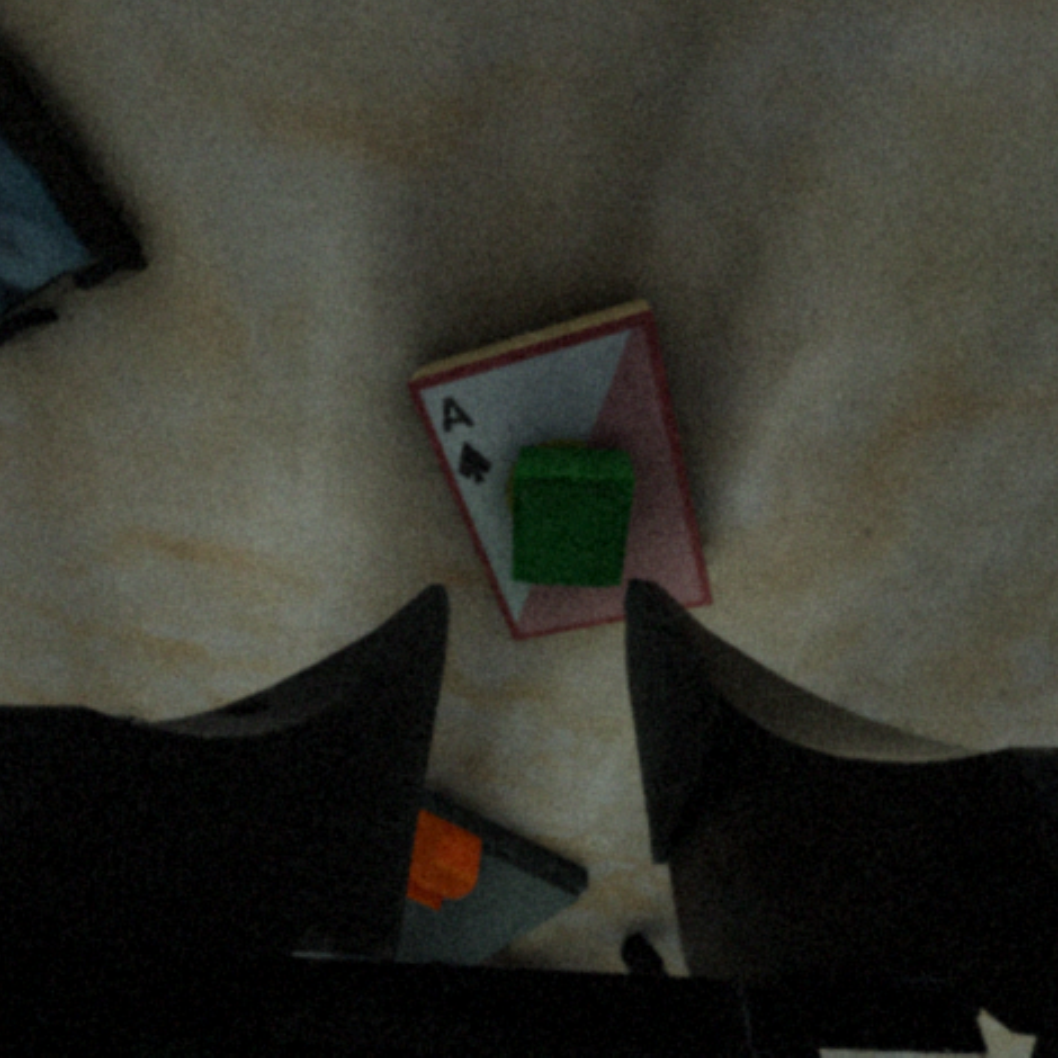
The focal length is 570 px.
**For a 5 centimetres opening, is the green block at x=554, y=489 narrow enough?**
Yes

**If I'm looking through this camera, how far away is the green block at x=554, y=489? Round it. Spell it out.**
Fourteen centimetres

